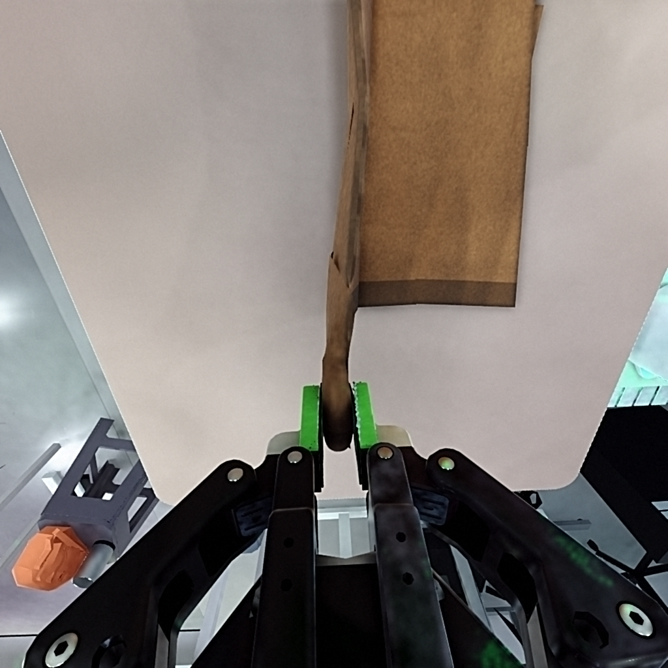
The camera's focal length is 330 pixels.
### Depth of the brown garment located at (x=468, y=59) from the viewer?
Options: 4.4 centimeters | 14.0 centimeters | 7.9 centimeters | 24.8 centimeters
24.8 centimeters

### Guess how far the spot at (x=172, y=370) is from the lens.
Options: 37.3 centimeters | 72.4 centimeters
37.3 centimeters

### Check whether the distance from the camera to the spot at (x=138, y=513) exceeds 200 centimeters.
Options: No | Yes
No

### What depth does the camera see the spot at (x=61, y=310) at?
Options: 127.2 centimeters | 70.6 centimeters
127.2 centimeters

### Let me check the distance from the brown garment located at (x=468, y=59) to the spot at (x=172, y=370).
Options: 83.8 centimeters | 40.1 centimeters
40.1 centimeters

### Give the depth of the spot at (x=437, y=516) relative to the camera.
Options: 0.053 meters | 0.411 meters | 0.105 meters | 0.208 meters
0.105 meters

